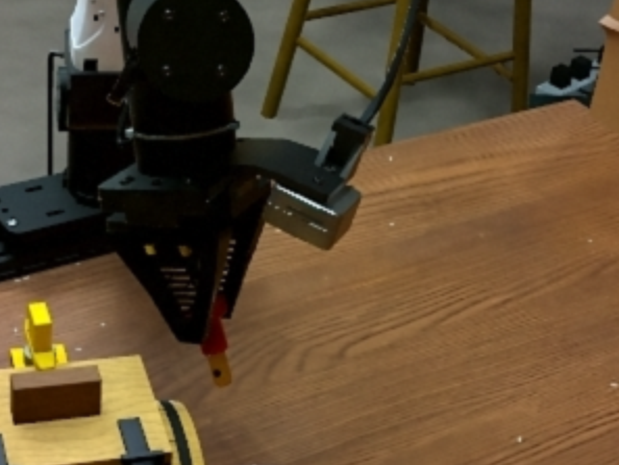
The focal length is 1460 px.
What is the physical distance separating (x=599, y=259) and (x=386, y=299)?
0.705ft

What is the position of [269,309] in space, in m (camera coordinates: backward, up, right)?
(-1.188, -0.063, -0.032)

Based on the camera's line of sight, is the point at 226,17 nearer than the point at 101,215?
Yes

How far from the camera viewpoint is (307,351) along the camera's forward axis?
3.760 feet

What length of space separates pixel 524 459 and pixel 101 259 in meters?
0.40

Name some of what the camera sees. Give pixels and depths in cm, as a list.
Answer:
- yellow knob (42,349): 79.2 cm

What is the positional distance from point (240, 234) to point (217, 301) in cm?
4.1

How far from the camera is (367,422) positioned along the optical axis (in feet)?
3.55

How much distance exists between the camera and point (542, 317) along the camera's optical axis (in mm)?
1219

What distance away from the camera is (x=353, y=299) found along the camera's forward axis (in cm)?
121.3

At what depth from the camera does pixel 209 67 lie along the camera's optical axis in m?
0.70

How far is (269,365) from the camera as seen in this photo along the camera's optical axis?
3.692 ft

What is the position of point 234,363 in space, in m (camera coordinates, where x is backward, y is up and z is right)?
(-1.123, -0.102, -0.058)

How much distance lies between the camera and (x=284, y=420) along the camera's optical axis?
3.520ft

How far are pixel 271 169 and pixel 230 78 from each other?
0.08m

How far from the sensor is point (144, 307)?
1.17 m
